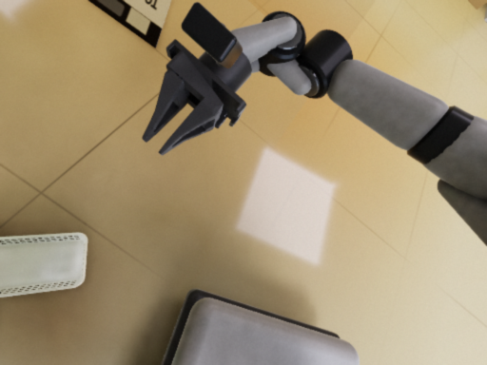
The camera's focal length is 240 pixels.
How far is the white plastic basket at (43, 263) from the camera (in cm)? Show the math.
Real size ≈ 13.1 cm
Edge pixels: (41, 234), (45, 291)
Size in the image = √((45 - 41)² + (291 - 234)²) = 57 px
Depth = focal length × real size / size in the image = 240 × 13.1 / 57 = 55.2 cm
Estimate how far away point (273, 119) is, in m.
0.99
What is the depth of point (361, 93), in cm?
27.1
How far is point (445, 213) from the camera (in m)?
1.23
